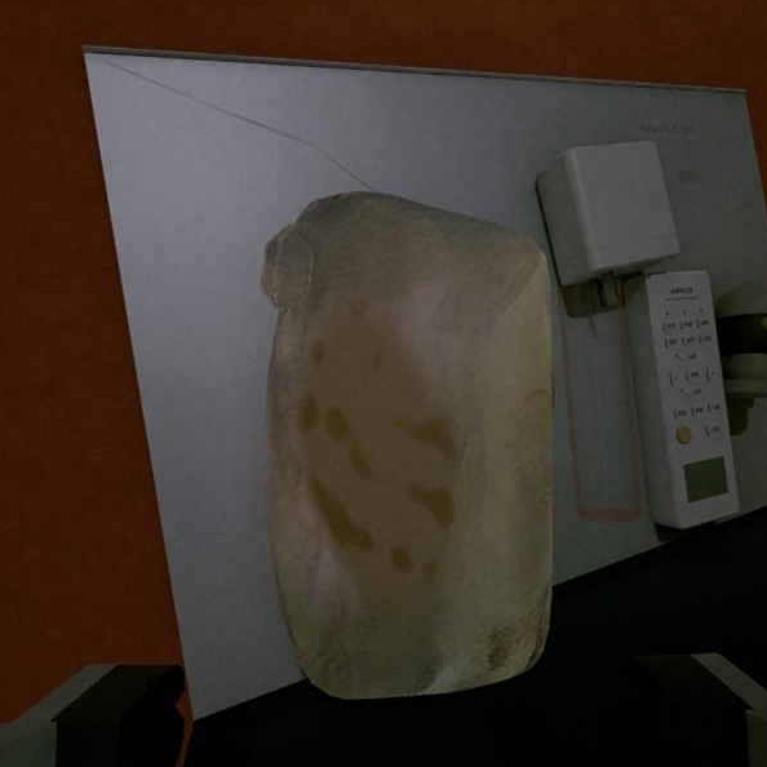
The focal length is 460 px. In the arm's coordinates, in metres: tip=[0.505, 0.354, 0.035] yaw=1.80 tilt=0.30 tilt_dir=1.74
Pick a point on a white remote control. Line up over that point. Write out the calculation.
White remote control: pixel (687, 451)
Spot straight below the gripper: (356, 588)
Offset right in the image ≈ 0.174 m
Offset up in the image ≈ 0.026 m
Image right, in the arm's axes = (cos(yaw), sin(yaw)) = (cos(1.80), sin(1.80)) = (-0.227, 0.974)
Image up, in the arm's axes = (-sin(yaw), cos(yaw)) = (-0.974, -0.227)
Move = offset right * image right + offset up * image up = 0.174 * (-0.227, 0.974) + 0.026 * (-0.974, -0.227) = (-0.065, 0.164) m
Goal = tip + move = (0.505, 0.354) + (-0.065, 0.164) = (0.440, 0.518) m
Distance to move = sqrt((-0.065)^2 + 0.164^2) = 0.176 m
Already lined up (within 0.02 m)? 0.176 >= 0.02, so no
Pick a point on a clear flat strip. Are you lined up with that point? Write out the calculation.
Clear flat strip: pixel (593, 455)
Spot straight below the gripper: (356, 588)
Offset right in the image ≈ 0.113 m
Offset up in the image ≈ 0.028 m
Image right, in the arm's axes = (cos(yaw), sin(yaw)) = (cos(1.80), sin(1.80)) = (-0.227, 0.974)
Image up, in the arm's axes = (-sin(yaw), cos(yaw)) = (-0.974, -0.227)
Move = offset right * image right + offset up * image up = 0.113 * (-0.227, 0.974) + 0.028 * (-0.974, -0.227) = (-0.053, 0.104) m
Goal = tip + move = (0.505, 0.354) + (-0.053, 0.104) = (0.452, 0.458) m
Distance to move = sqrt((-0.053)^2 + 0.104^2) = 0.117 m
Lined up (within 0.02 m)? 0.117 >= 0.02, so no
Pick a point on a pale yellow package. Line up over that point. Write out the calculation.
Pale yellow package: pixel (404, 399)
Spot straight below the gripper: (356, 588)
Offset right in the image ≈ 0.010 m
Offset up in the image ≈ 0.053 m
Image right, in the arm's axes = (cos(yaw), sin(yaw)) = (cos(1.80), sin(1.80)) = (-0.227, 0.974)
Image up, in the arm's axes = (-sin(yaw), cos(yaw)) = (-0.974, -0.227)
Move = offset right * image right + offset up * image up = 0.010 * (-0.227, 0.974) + 0.053 * (-0.974, -0.227) = (-0.054, -0.002) m
Goal = tip + move = (0.505, 0.354) + (-0.054, -0.002) = (0.451, 0.352) m
Distance to move = sqrt((-0.054)^2 + (-0.002)^2) = 0.054 m
Already lined up (within 0.02 m)? 0.054 >= 0.02, so no
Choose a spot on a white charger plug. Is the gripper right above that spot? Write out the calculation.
White charger plug: pixel (592, 225)
Spot straight below the gripper: (356, 588)
Offset right in the image ≈ 0.113 m
Offset up in the image ≈ 0.130 m
Image right, in the arm's axes = (cos(yaw), sin(yaw)) = (cos(1.80), sin(1.80)) = (-0.227, 0.974)
Image up, in the arm's axes = (-sin(yaw), cos(yaw)) = (-0.974, -0.227)
Move = offset right * image right + offset up * image up = 0.113 * (-0.227, 0.974) + 0.130 * (-0.974, -0.227) = (-0.152, 0.081) m
Goal = tip + move = (0.505, 0.354) + (-0.152, 0.081) = (0.353, 0.435) m
Distance to move = sqrt((-0.152)^2 + 0.081^2) = 0.172 m
Lined up (within 0.02 m)? 0.172 >= 0.02, so no
